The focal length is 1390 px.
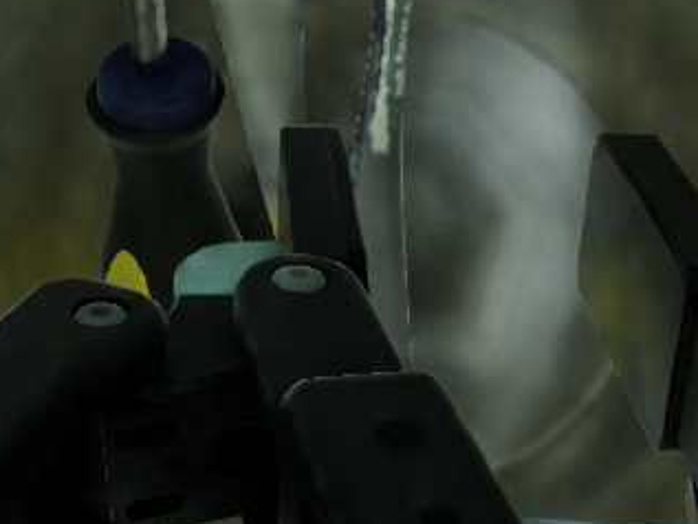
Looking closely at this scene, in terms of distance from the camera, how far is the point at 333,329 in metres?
0.119

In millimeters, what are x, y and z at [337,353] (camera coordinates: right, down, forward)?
(-1, 7, 115)

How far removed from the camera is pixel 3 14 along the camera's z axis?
0.264 metres

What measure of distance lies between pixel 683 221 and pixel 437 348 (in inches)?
6.03

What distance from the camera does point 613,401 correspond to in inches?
11.59

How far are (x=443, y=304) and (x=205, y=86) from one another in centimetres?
8.9

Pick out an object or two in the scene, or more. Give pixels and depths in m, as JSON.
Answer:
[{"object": "screwdriver", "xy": [146, 131], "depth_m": 0.228}]

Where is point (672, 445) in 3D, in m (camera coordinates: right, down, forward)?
(0.032, 0.018, 0.147)

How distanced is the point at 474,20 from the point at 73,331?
18.9 cm

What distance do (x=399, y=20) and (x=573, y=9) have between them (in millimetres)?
71

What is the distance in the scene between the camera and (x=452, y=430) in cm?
10.0

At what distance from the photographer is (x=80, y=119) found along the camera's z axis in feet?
0.946

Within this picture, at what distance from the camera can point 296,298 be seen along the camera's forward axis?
0.123 m

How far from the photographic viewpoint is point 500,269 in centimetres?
29.6

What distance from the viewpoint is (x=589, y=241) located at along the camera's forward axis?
0.174 metres
